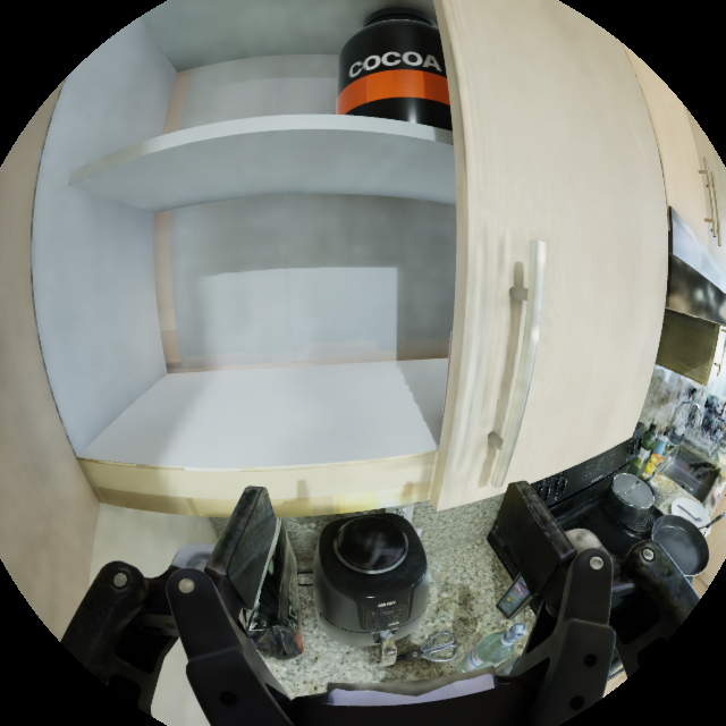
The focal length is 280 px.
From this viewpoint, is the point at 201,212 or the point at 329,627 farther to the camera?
the point at 329,627

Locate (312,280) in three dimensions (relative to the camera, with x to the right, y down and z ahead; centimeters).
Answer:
(-8.3, -13.5, 44.7)

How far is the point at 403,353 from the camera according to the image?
0.52 metres

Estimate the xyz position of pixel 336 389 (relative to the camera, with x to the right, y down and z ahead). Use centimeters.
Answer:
(-3.7, 3.7, 39.2)

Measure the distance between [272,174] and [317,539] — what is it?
78.1 cm

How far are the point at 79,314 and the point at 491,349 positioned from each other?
431mm

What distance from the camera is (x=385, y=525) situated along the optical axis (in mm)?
520

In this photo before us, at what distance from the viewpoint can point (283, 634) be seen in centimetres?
39.6

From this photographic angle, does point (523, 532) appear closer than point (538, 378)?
Yes

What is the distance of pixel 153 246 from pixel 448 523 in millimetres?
969

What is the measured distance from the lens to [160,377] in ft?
1.36

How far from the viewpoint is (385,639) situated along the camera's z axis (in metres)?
0.38

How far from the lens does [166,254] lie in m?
0.38

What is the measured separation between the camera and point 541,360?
22.4cm

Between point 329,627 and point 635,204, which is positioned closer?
point 635,204

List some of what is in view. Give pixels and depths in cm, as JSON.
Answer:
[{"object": "clear bottle", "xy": [479, 658], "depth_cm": 29.8}, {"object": "air fryer", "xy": [365, 597], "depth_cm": 37.2}, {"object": "cabinet door", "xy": [548, 401], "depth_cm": 24.1}, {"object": "cookware", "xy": [621, 482], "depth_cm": 68.9}, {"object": "pot", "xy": [630, 517], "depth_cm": 58.2}]

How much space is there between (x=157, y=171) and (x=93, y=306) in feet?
0.59

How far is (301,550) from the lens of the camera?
64.4 centimetres
